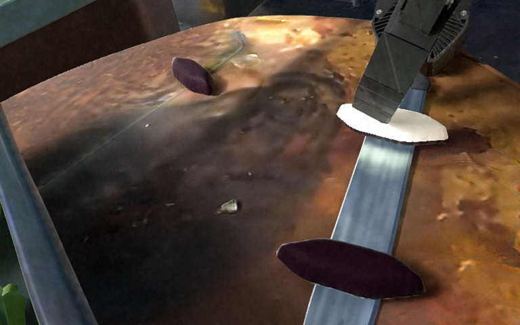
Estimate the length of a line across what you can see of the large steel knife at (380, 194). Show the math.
Physical size ≈ 3.3 cm
Edges: (348, 186), (402, 200)
Apparent size = sqrt((402 - 348)^2 + (200 - 186)^2) = 56 px
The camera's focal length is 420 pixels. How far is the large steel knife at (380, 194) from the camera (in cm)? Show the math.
Depth = focal length * physical size / apparent size = 420 * 3.3 / 56 = 24.8 cm
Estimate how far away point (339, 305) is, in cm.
21.1
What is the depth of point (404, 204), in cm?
25.6
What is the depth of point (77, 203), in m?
0.305
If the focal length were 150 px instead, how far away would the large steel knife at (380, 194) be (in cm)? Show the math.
Depth = focal length * physical size / apparent size = 150 * 3.3 / 56 = 8.8 cm
